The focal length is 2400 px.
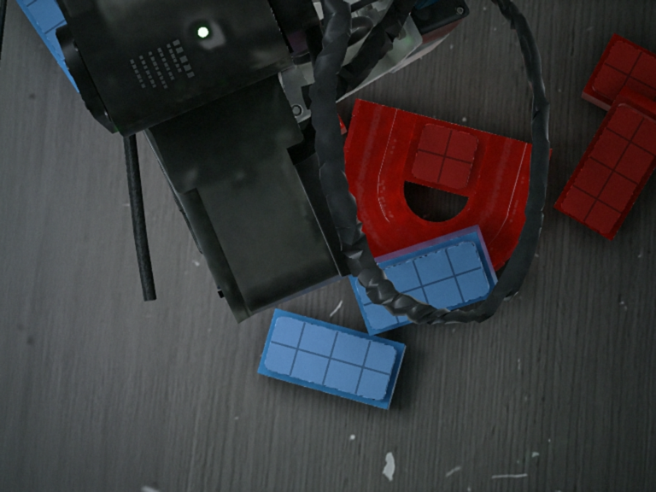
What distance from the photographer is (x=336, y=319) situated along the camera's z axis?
3.788 ft

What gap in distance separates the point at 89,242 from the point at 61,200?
0.03 m

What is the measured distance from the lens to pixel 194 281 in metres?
1.16

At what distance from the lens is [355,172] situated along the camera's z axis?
3.778ft

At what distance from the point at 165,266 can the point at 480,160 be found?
0.528 ft

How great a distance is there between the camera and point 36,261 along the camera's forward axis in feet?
3.83

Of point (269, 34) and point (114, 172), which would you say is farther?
point (114, 172)

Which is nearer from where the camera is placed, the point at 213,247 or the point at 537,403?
the point at 213,247

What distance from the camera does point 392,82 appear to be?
116.3 cm

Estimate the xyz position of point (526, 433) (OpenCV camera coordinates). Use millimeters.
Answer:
(95, 89, 1144)

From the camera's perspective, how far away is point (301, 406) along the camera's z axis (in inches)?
45.35

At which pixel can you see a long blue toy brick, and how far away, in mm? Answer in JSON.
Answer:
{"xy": [328, 367], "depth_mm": 1128}

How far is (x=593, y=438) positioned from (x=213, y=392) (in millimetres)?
183

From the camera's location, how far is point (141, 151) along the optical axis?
45.95 inches

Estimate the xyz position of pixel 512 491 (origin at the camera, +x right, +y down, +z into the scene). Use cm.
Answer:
(8.7, 11.7, 114.2)

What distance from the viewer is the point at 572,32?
1159 mm

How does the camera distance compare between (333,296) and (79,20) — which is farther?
(333,296)

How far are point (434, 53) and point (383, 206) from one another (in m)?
0.08
